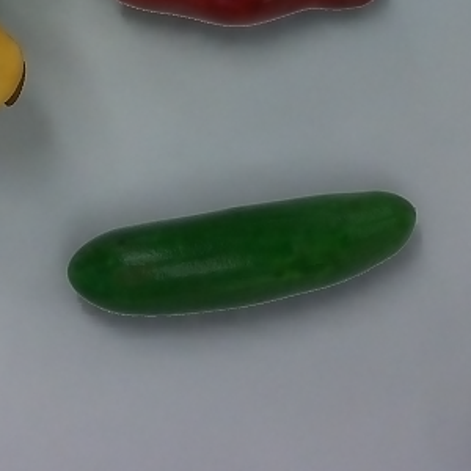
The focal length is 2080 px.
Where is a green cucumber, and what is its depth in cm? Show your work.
Position in the image: (346, 237)
Edge pixels: (70, 285), (414, 227)
Size in pixels = sqrt((414 - 70)**2 + (285 - 227)**2) = 349 px
Real size ~ 16.5 cm
Distance from the camera = focal length * real size / size in pixels = 2080 * 16.5 / 349 = 98.3 cm
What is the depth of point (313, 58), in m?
1.03
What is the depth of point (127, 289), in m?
0.95
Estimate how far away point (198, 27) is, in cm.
102.6
